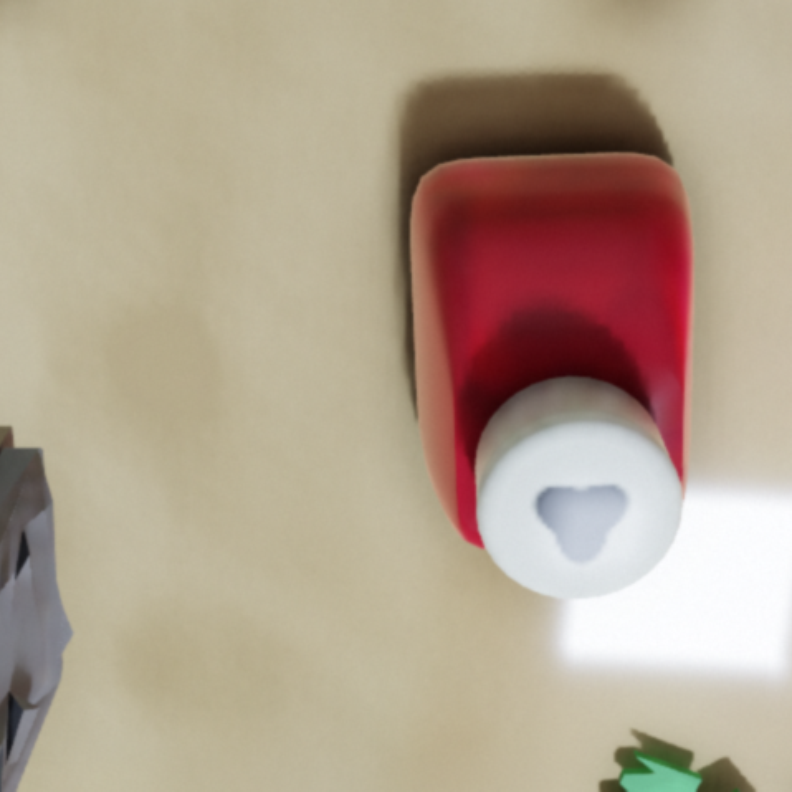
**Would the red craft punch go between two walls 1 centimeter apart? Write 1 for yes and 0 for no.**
0

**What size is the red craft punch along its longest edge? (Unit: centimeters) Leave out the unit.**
3.7

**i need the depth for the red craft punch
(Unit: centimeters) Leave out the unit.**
10.8

